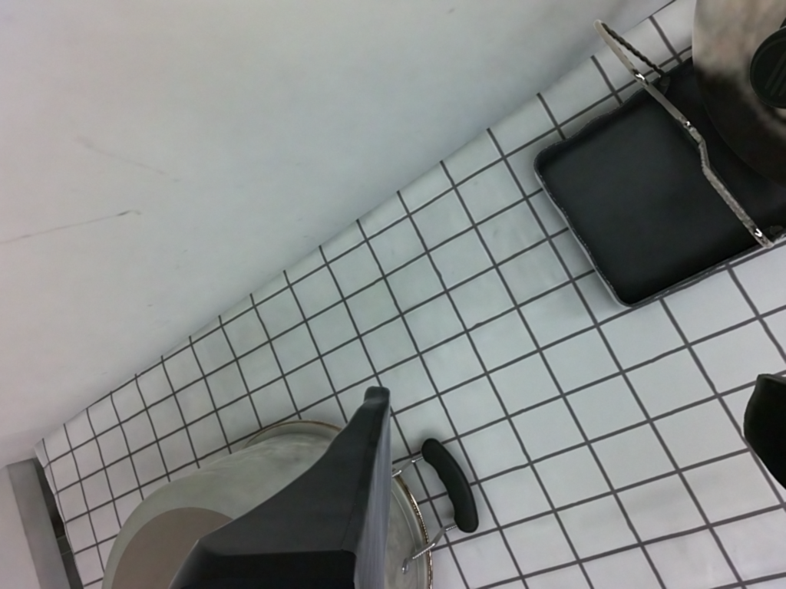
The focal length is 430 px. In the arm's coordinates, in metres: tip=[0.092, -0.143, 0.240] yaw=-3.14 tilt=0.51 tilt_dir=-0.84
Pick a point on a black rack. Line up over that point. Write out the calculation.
Black rack: pixel (652, 164)
Going straight down, the gripper lands at: (563, 349)
Gap right in the image ~ 0.069 m
Gap up in the image ~ 0.138 m
Image right, in the arm's axes = (cos(yaw), sin(yaw)) = (cos(-3.14), sin(-3.14)) = (-1.000, -0.002)
Image up, in the arm's axes = (-sin(yaw), cos(yaw)) = (0.002, -1.000)
Move = gap right * image right + gap up * image up = 0.069 * (-1.000, -0.002) + 0.138 * (0.002, -1.000) = (-0.069, -0.138) m
Target = tip + move = (0.092, -0.143) + (-0.069, -0.138) = (0.023, -0.281) m
Distance to move = sqrt((-0.069)**2 + (-0.138)**2) = 0.154 m
Already lined up (within 0.02 m)? 0.154 >= 0.02, so no
